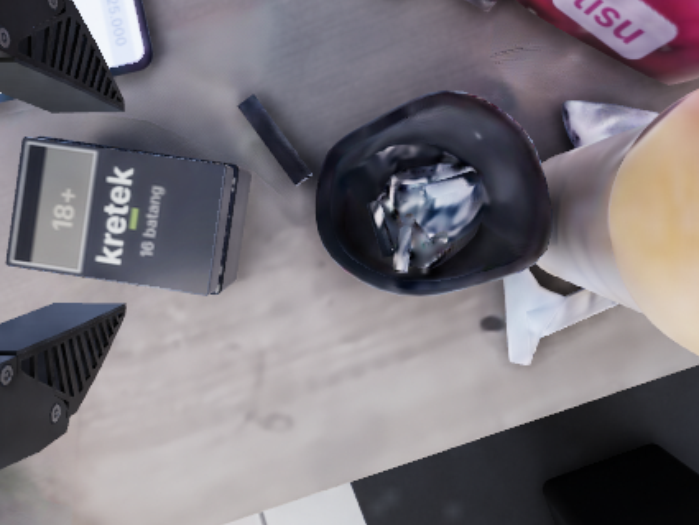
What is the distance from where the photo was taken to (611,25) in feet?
0.784

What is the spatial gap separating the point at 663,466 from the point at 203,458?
557 mm

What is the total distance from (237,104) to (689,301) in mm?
213

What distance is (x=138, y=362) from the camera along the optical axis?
276 millimetres

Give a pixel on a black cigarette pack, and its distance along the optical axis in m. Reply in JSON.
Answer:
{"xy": [81, 221], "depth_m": 0.211}

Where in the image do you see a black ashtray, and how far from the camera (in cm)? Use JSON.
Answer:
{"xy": [515, 185], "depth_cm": 22.3}

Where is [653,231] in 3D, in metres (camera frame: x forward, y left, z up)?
(0.133, -0.073, 0.008)

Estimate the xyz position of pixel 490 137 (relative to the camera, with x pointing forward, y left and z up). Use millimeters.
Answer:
(219, -58, 52)

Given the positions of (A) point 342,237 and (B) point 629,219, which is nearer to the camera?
(B) point 629,219

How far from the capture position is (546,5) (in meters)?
0.250

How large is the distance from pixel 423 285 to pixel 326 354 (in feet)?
0.229

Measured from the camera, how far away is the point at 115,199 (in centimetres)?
21.0

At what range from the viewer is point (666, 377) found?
0.668m

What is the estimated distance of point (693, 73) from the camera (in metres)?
0.247

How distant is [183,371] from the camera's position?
0.277 meters

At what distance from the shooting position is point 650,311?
6.04 inches

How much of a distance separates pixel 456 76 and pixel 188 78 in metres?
0.139

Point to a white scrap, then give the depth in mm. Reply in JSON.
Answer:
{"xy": [525, 305], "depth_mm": 273}

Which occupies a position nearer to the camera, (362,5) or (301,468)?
(362,5)

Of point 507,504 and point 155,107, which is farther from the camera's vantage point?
point 507,504
